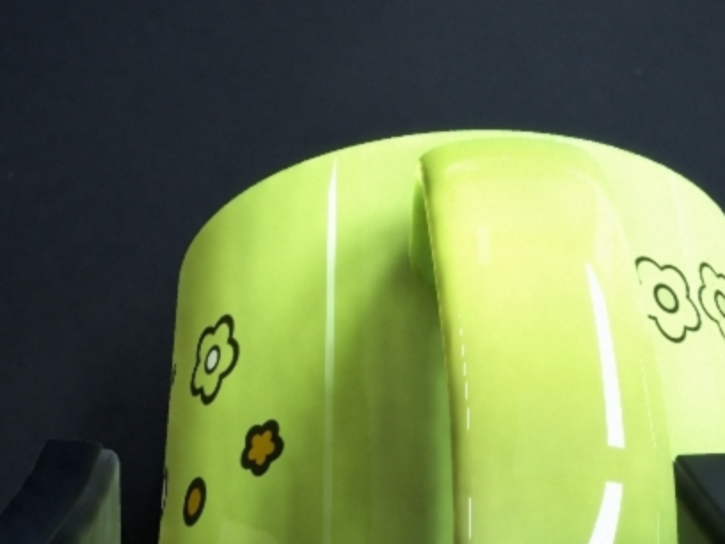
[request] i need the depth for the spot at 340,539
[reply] 13.5 centimeters.
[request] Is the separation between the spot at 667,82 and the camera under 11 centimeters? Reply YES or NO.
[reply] NO.
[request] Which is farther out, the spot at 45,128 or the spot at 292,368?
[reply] The spot at 45,128.
